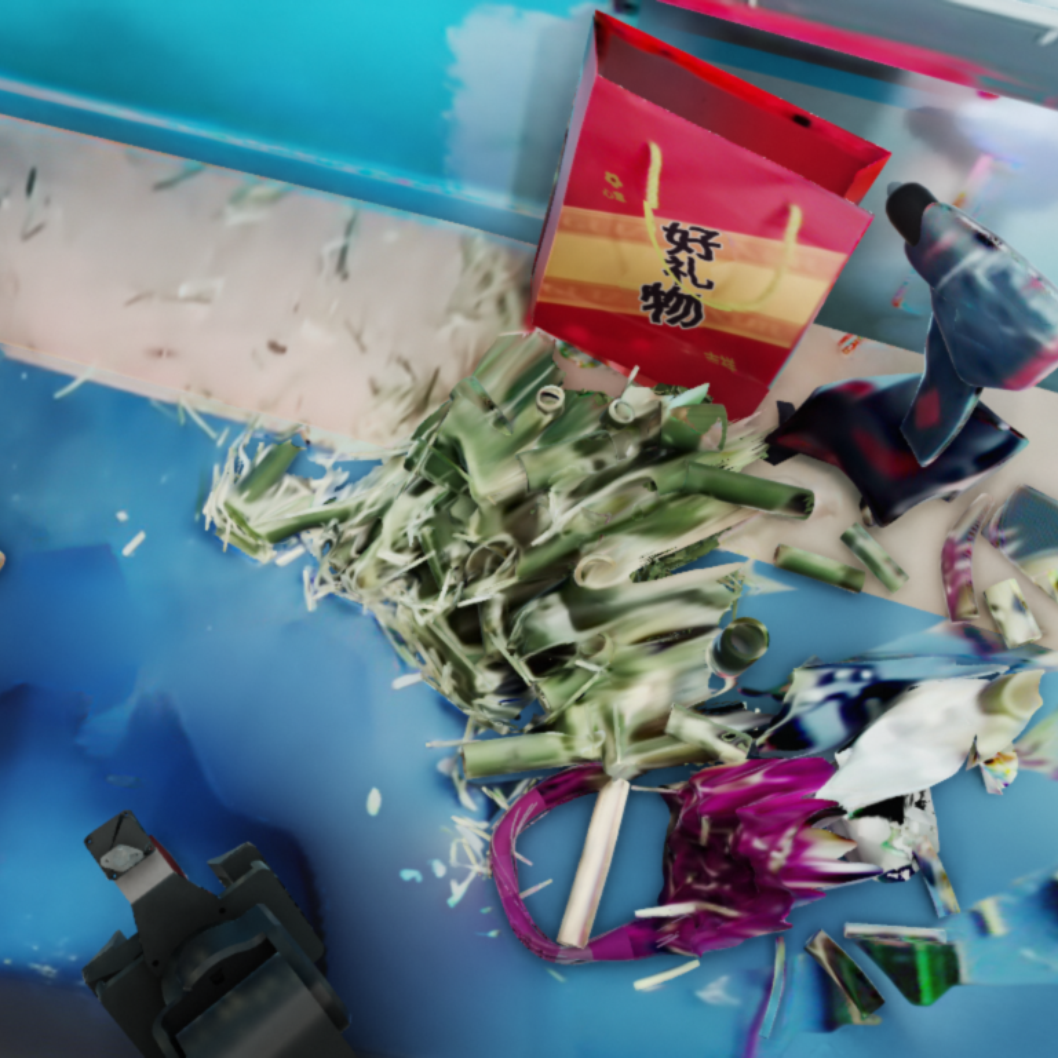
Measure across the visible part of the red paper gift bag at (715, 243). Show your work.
True size: about 21.0 cm
Opposite edges: (556, 166), (826, 297)
Size in pixels = sqrt((826 - 556)^2 + (297 - 166)^2) = 300 px
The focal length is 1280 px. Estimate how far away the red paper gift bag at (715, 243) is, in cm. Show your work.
Depth = focal length * true size / size in pixels = 1280 * 21.0 / 300 = 89.6 cm
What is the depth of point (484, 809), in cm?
84.7
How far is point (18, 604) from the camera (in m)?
0.86
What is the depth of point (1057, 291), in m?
0.81
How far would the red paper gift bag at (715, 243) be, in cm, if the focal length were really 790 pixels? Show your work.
Depth = focal length * true size / size in pixels = 790 * 21.0 / 300 = 55.3 cm
